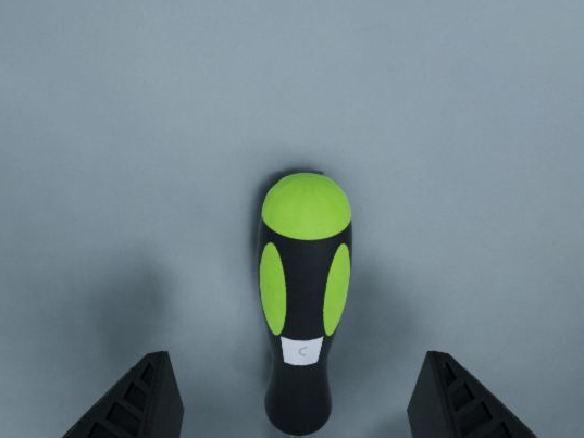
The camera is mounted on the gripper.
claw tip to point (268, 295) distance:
2.5 cm.
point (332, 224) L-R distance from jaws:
Right: 0.9 cm.
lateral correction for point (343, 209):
Right.
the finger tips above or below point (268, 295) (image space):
Below.
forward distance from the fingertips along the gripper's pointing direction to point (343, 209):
3.1 cm.
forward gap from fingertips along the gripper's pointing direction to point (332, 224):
2.6 cm.
